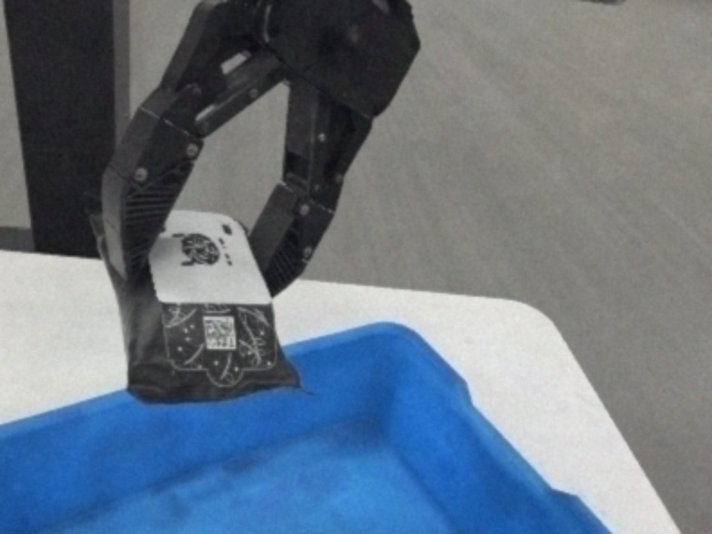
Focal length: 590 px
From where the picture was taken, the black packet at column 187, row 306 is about 0.247 meters away.
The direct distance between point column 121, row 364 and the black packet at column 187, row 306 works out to 0.243 meters.
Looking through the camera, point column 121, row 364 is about 0.452 meters away.
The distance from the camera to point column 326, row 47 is 0.251 meters.
